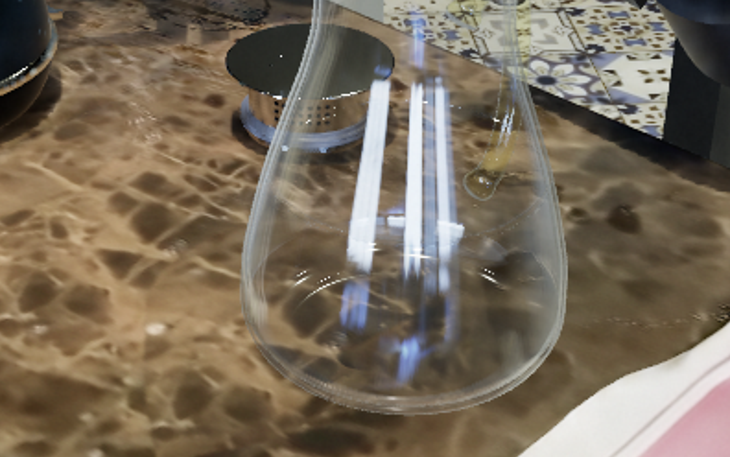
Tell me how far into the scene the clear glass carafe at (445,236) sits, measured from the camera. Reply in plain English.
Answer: About 26.0 inches from the camera.
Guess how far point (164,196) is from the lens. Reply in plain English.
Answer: Its depth is about 33.6 inches.
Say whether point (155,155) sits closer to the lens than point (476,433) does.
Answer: nope
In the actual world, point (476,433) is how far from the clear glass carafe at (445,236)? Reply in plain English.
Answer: Approximately 3.6 inches.
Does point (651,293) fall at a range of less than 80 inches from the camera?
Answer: yep
